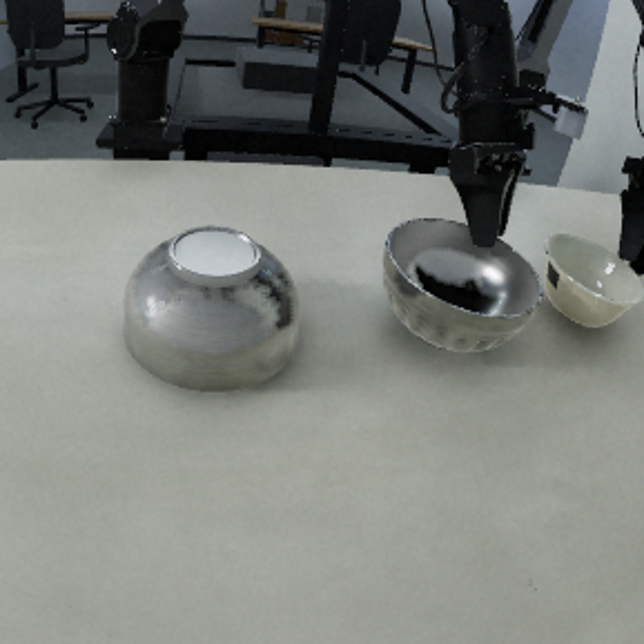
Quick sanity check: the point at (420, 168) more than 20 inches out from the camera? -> yes
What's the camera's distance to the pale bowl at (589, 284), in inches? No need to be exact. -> 18 inches
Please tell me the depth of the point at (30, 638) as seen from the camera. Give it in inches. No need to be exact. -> 6 inches
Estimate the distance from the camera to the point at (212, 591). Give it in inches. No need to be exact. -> 8 inches
